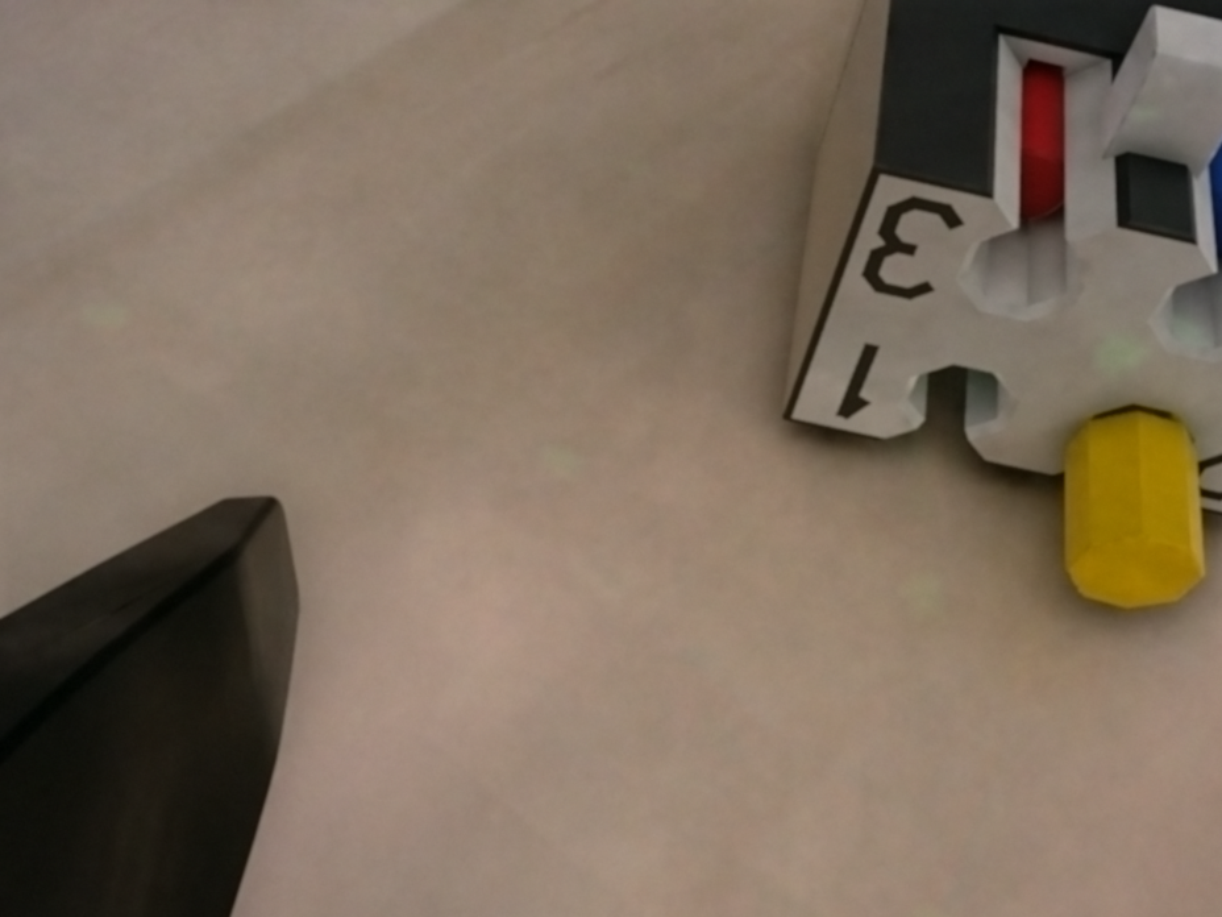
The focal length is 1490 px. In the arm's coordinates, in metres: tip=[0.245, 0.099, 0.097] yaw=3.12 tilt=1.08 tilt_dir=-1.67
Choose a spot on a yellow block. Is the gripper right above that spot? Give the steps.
Yellow block: at (1134, 560)
Where the gripper would land: (713, 785)
Gap right in the picture ≈ 0.042 m
Gap up in the picture ≈ 0.022 m
Picture right, in the arm's axes = (cos(yaw), sin(yaw)) = (cos(3.12), sin(3.12)) = (-1.000, 0.022)
Picture up, in the arm's axes = (-sin(yaw), cos(yaw)) = (-0.022, -1.000)
Move = gap right · picture right + gap up · picture up = 0.042 · (-1.000, 0.022) + 0.022 · (-0.022, -1.000) = (-0.042, -0.021) m
Goal = tip + move = (0.245, 0.099) + (-0.042, -0.021) = (0.203, 0.078) m
Distance to move = √((-0.042)² + (-0.021)²) = 0.047 m
Lined up (within 0.02 m)? 0.047 ≥ 0.02, so no
